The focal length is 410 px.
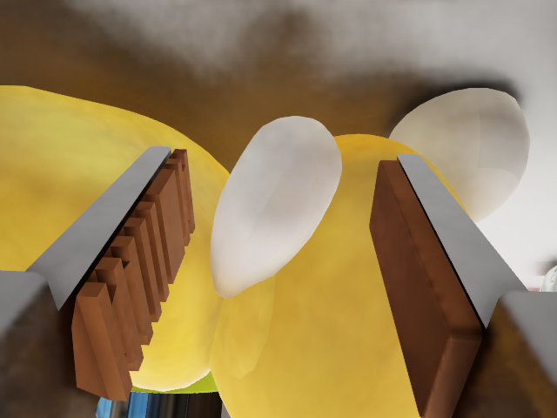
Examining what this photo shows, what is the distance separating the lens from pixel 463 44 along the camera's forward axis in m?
0.094

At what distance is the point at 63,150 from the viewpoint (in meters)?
0.075

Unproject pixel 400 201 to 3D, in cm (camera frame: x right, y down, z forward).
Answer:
(1.7, -0.1, 5.7)

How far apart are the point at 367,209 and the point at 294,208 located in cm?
2.2

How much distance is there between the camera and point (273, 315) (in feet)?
0.296

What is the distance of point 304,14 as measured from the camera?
87 millimetres

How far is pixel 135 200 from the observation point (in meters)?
0.055

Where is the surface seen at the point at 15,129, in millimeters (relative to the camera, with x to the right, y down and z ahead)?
(-48, -15, 75)

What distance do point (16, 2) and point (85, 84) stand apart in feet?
0.095

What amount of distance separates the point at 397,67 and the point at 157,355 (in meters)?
0.091

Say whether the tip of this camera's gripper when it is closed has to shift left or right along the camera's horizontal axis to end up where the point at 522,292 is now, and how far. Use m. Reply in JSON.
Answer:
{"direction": "right", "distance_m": 0.020}

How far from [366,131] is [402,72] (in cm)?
3.0

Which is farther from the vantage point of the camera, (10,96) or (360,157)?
(360,157)

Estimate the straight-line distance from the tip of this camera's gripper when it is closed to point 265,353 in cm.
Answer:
3.8

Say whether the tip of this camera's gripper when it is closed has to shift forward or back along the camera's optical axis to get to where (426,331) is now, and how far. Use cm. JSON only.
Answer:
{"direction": "back", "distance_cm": 3.1}

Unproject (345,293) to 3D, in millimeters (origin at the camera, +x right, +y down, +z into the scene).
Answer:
(14, 18, 87)

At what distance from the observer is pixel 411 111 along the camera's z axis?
0.120 metres

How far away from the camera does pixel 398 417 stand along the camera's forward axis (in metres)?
0.094

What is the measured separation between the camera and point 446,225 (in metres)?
0.051

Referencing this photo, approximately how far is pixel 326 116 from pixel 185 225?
71 mm

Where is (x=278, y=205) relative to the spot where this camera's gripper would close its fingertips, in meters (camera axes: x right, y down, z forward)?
(-0.001, 0.002, 0.002)

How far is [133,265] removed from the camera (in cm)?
4.7

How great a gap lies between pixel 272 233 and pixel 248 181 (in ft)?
0.037
